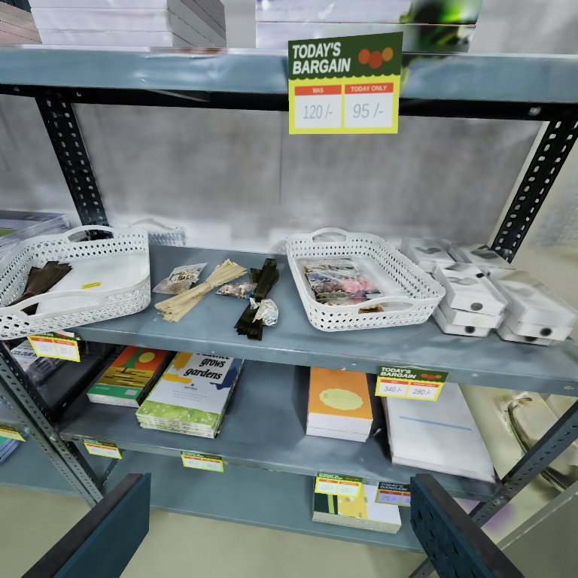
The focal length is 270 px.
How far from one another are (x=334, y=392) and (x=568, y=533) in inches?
24.95

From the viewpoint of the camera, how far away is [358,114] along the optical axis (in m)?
0.260

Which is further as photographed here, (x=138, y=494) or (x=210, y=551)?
(x=210, y=551)

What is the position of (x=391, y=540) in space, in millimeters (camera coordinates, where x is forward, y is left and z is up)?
(819, -317, -776)

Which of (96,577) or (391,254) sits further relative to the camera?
(391,254)

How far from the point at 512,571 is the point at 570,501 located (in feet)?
3.352

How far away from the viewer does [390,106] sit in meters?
0.255

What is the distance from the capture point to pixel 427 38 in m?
0.249

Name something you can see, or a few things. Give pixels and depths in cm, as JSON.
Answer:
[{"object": "white box", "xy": [552, 334], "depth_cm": 43.8}, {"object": "white basket", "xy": [113, 279], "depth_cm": 60.4}]

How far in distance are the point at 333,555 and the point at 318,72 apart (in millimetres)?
1560

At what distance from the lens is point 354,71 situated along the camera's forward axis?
0.804 ft

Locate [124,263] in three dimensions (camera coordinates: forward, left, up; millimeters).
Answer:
(675, 418, 66)

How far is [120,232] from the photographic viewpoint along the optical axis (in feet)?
2.296

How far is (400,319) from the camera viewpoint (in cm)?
47.8

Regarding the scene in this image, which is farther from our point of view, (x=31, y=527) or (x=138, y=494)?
(x=31, y=527)

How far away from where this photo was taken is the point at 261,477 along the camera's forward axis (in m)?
0.953

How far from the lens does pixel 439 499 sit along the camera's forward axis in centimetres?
8.4

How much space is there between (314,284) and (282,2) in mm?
435
